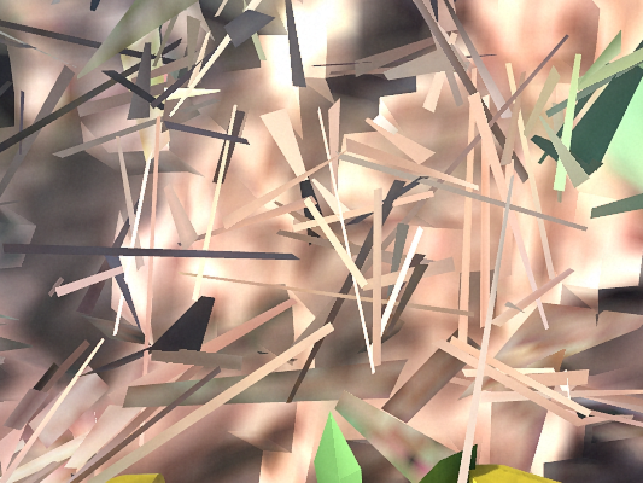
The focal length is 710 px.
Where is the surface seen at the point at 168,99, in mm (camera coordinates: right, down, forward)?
(-21, -19, 97)

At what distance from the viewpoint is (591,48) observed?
0.341 feet

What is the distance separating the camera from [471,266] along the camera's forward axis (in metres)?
0.105

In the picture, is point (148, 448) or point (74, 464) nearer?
point (148, 448)

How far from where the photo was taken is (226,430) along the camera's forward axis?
0.369 ft

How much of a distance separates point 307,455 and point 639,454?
4.9 cm

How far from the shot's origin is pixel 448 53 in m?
0.092

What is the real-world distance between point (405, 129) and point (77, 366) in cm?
6.3

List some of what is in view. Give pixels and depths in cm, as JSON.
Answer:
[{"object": "small green weed", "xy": [340, 459], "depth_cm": 7.7}]

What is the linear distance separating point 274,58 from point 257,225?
0.086 feet

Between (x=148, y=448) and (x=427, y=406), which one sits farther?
(x=427, y=406)

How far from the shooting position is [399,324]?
0.363 feet

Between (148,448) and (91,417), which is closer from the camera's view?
(148,448)

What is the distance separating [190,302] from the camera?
0.359ft

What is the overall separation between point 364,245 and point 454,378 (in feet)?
0.089

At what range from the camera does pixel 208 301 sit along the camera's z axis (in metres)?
0.106

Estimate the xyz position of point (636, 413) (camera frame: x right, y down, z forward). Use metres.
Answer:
(0.044, 0.024, 0.101)

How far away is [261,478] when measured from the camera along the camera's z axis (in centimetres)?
11.4
